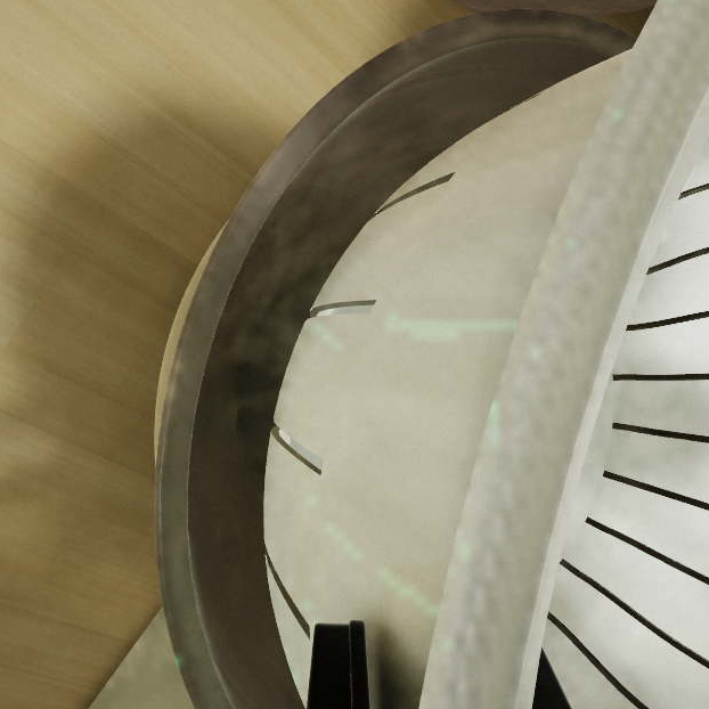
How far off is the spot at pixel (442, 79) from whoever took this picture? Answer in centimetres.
Around 20.0 centimetres
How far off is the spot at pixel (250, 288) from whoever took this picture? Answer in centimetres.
Around 27.7 centimetres
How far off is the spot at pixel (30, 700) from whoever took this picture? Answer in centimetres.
Around 26.1 centimetres
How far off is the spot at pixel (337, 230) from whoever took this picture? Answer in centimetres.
Around 29.4 centimetres
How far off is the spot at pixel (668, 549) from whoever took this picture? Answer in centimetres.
Around 25.5 centimetres
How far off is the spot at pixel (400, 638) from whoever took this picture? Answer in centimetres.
Around 8.6 centimetres
